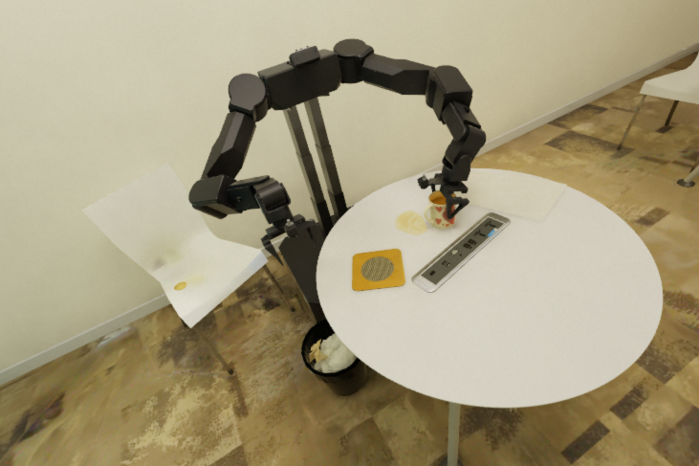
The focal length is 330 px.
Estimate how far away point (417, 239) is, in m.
1.050
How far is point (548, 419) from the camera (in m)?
1.242
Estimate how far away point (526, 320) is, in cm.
77.7
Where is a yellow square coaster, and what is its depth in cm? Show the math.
Location: (382, 269)
Edges: (352, 272), (403, 266)
Size in the image = sqrt((403 - 352)^2 + (272 - 266)^2) = 51 px
Actual size ≈ 15.3 cm
Distance from the camera = focal length * actual size / size in the image = 330 * 15.3 / 51 = 99.0 cm
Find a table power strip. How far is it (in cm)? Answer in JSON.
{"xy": [471, 241], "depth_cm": 99.2}
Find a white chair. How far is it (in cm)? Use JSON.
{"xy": [154, 215], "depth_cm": 163.6}
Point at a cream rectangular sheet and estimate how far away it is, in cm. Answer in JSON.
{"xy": [517, 197], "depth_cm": 109.9}
